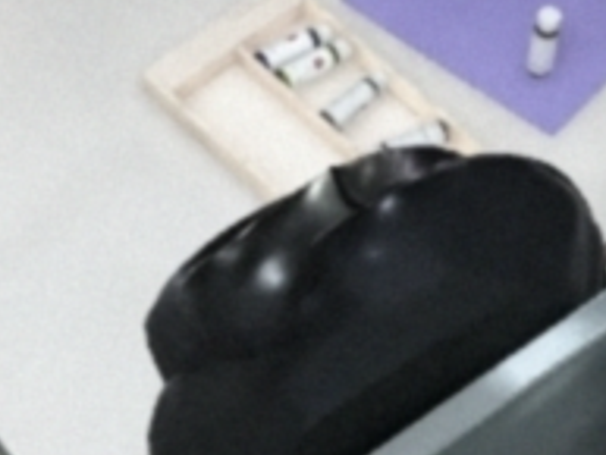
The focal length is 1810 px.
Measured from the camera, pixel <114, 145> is 168.7 centimeters away.
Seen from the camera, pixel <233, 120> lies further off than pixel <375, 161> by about 54.9 centimeters.
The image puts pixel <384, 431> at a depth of 108.7 centimeters.
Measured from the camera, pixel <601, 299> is 112.7 centimeters away.
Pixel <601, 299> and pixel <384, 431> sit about 16.2 centimeters from each other.
